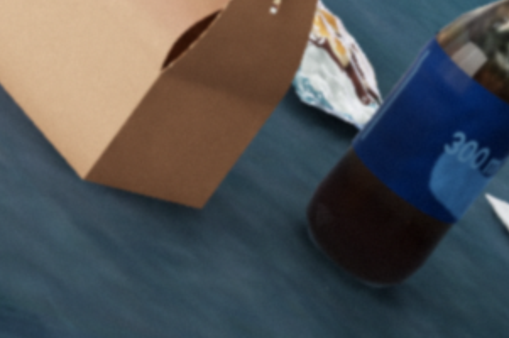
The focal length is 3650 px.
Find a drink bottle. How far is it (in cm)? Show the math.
Position in the image: (369, 212)
Edges: (385, 99), (490, 180)
Span in the image = sqrt((490 - 385)^2 + (180 - 99)^2) = 133 px
Physical span: about 5.7 cm
Depth = focal length * physical span / span in the image = 3650 * 5.7 / 133 = 156.4 cm
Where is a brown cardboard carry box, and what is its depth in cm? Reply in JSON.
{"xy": [119, 81], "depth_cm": 146.4}
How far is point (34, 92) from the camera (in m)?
1.490
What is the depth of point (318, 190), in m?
1.591
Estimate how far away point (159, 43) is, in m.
1.457
